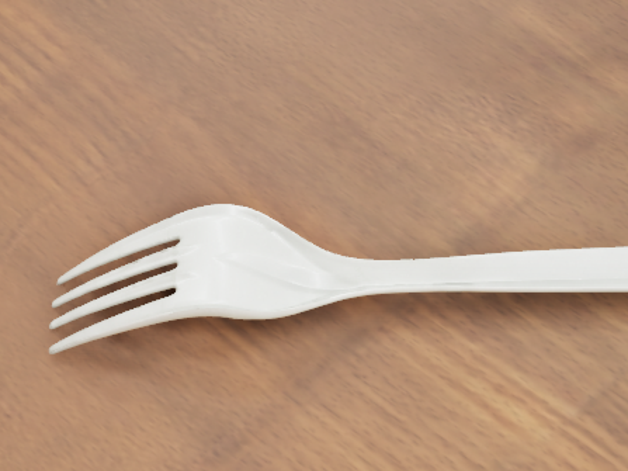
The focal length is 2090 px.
### What's the range from the camera to the white fork at (250, 267)?
Roughly 423 mm.

### How much depth separates the spot at pixel (433, 353) from the spot at pixel (30, 31)?
Roughly 71 mm.

### Depth estimate for the spot at pixel (531, 376), please.
Roughly 414 mm.

### Say whether the spot at pixel (205, 281) is located less than 170 mm from the camera that shot this. True or false?
False.

### How far does the spot at pixel (336, 35) lie from the point of view of this shot?
Roughly 477 mm.

### Using depth, how far is the spot at pixel (336, 35) from the white fork at (250, 267)?
Roughly 78 mm.

### Range to the spot at pixel (288, 367)?
Roughly 423 mm.

### For this image, is the spot at pixel (520, 42) less than 200 mm away from the camera? True or false?
False.

